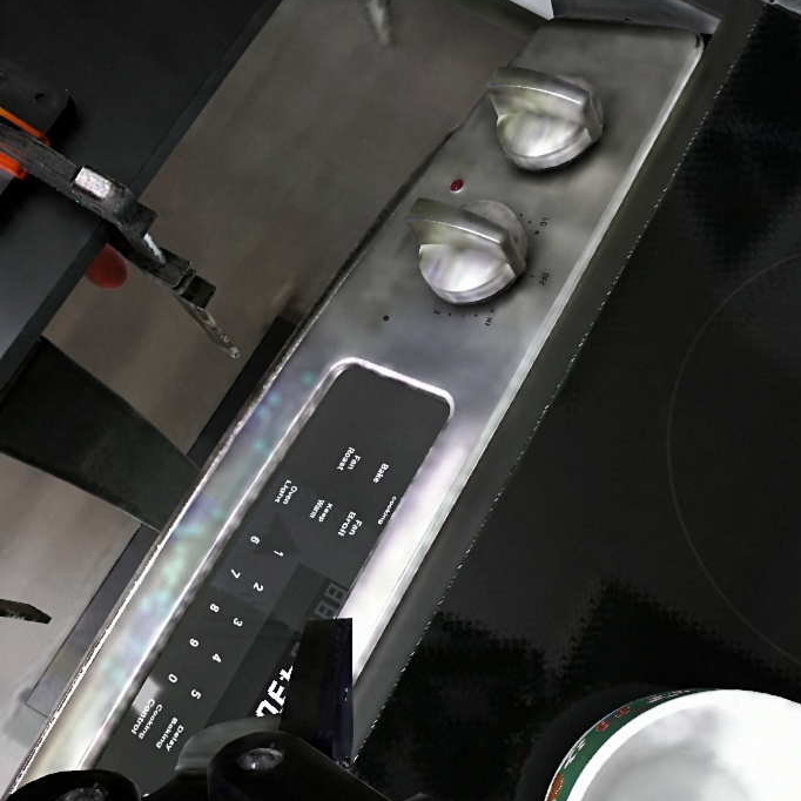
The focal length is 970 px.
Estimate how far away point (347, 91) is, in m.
1.50
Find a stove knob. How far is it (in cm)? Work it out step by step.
Position in the image: (487, 255)
Endpoints: (419, 249), (525, 254)
Apparent size = sqrt((525 - 419)^2 + (254 - 249)^2) = 106 px
True size ≈ 5.2 cm
Distance from the camera = focal length * true size / apparent size = 970 * 5.2 / 106 = 47.6 cm
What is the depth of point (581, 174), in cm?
46.3
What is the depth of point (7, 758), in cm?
126.1
